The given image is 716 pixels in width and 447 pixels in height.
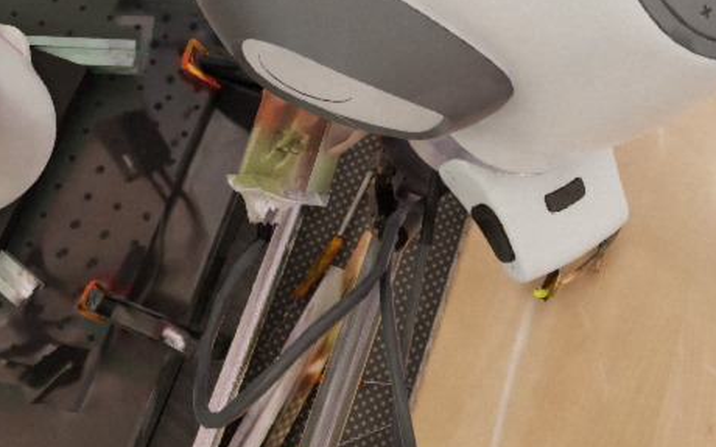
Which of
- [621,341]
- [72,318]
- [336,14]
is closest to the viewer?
[336,14]

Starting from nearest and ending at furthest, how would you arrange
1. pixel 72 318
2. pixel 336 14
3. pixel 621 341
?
pixel 336 14
pixel 621 341
pixel 72 318

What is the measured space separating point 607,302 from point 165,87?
39.8 cm

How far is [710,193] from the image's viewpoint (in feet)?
1.784

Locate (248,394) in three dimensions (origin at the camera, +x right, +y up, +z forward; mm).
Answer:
(-38, -59, 272)

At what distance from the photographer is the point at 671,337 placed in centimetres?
52.1

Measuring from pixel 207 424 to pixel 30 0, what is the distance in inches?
20.61

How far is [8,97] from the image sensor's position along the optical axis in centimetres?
56.9

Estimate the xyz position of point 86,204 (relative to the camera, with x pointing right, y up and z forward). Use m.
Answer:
(-0.217, 0.015, 0.635)

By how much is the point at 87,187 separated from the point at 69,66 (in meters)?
0.099

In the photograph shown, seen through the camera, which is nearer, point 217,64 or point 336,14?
point 336,14

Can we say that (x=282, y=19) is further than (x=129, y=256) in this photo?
No

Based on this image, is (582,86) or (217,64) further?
(217,64)

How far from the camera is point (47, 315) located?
61.2 centimetres

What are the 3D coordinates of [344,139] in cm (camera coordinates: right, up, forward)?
(-0.6, 3.8, 35.3)

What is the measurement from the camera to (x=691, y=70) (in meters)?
0.202

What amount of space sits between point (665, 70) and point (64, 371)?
1.661ft

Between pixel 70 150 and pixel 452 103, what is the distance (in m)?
0.488

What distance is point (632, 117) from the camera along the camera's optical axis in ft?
0.762

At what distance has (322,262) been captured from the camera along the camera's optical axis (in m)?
0.650

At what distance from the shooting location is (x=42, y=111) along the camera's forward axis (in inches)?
24.14

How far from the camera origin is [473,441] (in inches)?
20.00

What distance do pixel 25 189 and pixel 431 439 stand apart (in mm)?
363
